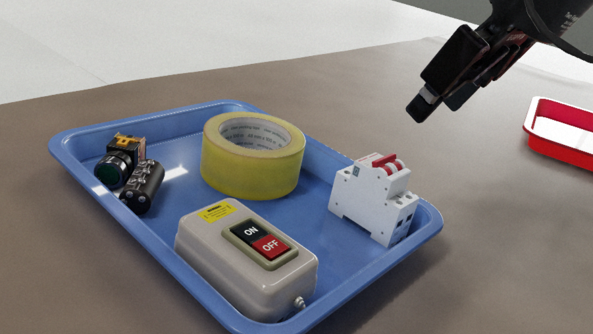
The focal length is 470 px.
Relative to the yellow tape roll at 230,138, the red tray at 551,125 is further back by 369 millimetres.
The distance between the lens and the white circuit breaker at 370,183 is 449 millimetres.
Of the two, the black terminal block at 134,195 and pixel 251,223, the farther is the black terminal block at 134,195.
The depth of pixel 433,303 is 406 millimetres.
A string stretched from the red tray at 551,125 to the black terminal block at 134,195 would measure 805 millimetres.
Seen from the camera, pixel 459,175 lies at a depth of 650 millimetres.
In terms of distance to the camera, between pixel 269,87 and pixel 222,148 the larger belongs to pixel 269,87.
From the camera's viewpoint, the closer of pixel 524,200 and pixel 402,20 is pixel 524,200.
